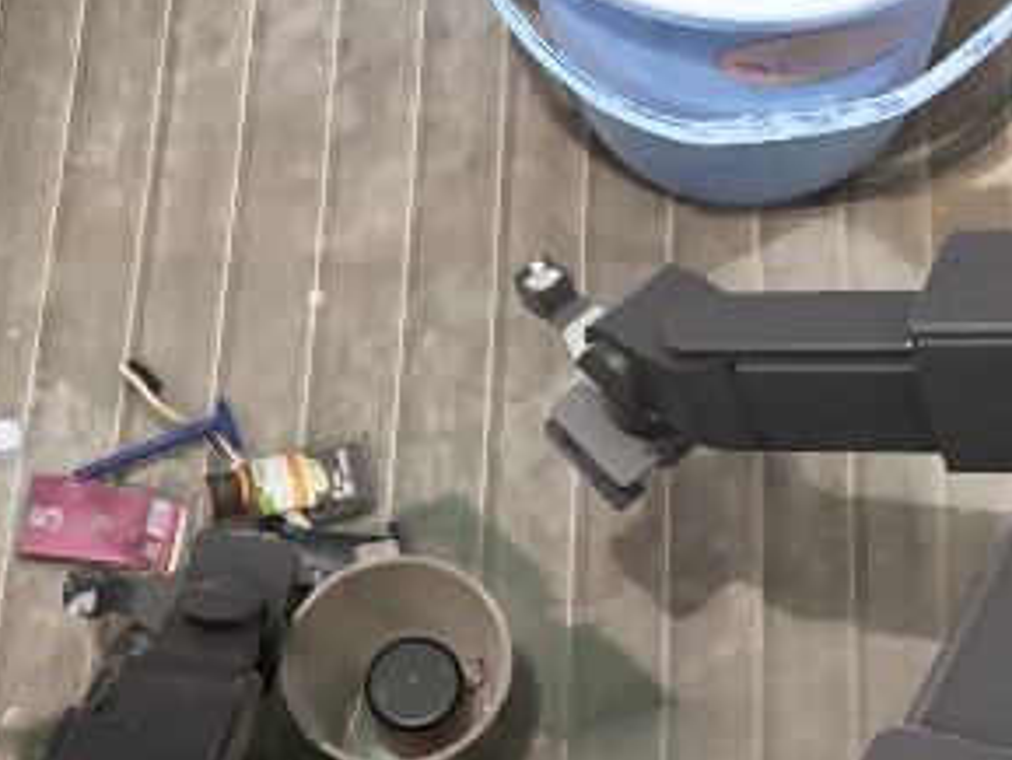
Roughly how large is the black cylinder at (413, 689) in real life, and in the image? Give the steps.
True size ≈ 6.9 cm
Endpoints: (378, 728), (451, 647)
Size in pixels = √((451 − 378)² + (728 − 647)²) = 109 px
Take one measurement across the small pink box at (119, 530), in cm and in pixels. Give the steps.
True size ≈ 10.5 cm
Endpoints: (28, 515), (181, 541)
Size in pixels = √((181 − 28)² + (541 − 515)²) = 155 px
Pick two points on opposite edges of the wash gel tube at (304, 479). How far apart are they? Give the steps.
True size ≈ 8.8 cm
Endpoints: (248, 490), (367, 467)
Size in pixels = √((367 − 248)² + (490 − 467)²) = 121 px
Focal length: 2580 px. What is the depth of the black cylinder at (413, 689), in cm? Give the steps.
Depth = focal length × true size / size in pixels = 2580 × 6.9 / 109 = 163.3 cm
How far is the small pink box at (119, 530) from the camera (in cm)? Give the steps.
Depth = focal length × true size / size in pixels = 2580 × 10.5 / 155 = 174.8 cm
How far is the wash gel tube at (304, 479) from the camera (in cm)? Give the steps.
Depth = focal length × true size / size in pixels = 2580 × 8.8 / 121 = 187.6 cm
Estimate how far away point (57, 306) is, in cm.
185.7
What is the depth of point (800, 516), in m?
1.814
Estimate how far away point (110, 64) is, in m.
1.948
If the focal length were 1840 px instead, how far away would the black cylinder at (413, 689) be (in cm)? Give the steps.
Depth = focal length × true size / size in pixels = 1840 × 6.9 / 109 = 116.5 cm
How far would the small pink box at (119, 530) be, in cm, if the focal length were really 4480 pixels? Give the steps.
Depth = focal length × true size / size in pixels = 4480 × 10.5 / 155 = 303.5 cm
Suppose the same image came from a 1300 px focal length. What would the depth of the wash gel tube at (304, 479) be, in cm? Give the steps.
Depth = focal length × true size / size in pixels = 1300 × 8.8 / 121 = 94.5 cm
